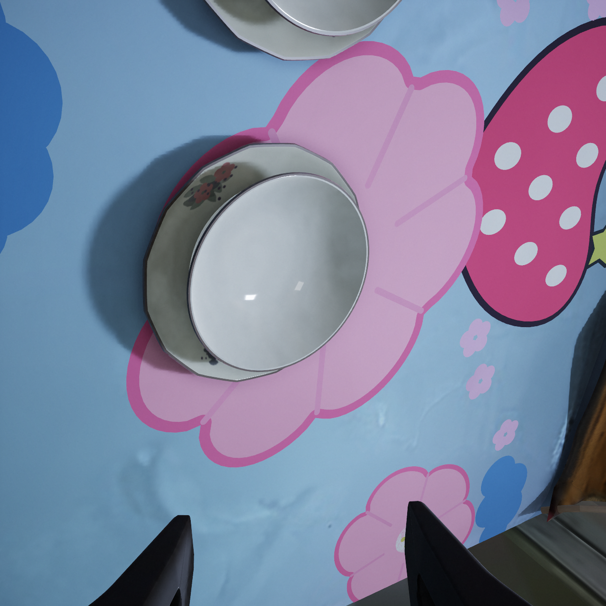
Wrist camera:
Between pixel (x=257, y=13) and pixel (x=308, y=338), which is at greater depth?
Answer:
pixel (x=308, y=338)
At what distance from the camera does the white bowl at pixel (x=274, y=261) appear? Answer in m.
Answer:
0.304
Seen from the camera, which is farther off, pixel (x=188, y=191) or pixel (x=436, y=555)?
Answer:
pixel (x=188, y=191)
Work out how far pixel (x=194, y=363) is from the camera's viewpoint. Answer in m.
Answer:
0.294
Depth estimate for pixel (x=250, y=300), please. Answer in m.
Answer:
0.303
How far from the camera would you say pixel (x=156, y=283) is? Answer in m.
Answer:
0.272
